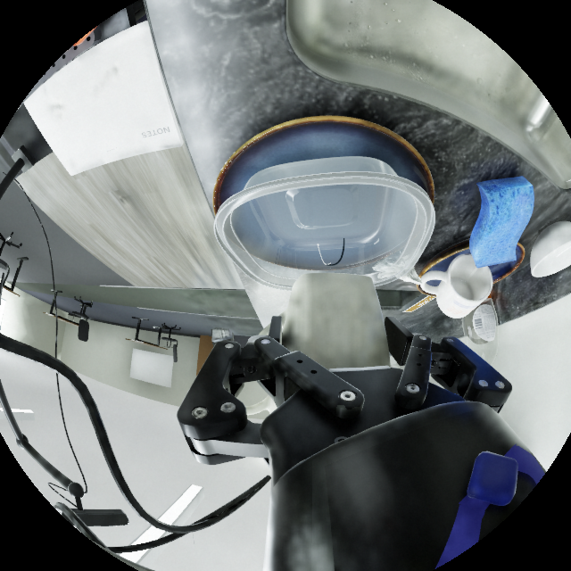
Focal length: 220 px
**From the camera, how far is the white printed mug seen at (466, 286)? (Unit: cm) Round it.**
31

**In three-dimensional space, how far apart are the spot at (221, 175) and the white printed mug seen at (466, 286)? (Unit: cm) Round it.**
43

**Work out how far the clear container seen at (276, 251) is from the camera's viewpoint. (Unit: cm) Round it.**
26

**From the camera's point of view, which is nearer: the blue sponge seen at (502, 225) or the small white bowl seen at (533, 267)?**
blue sponge

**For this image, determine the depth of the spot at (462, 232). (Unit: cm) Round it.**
23

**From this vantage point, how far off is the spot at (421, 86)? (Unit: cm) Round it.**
13

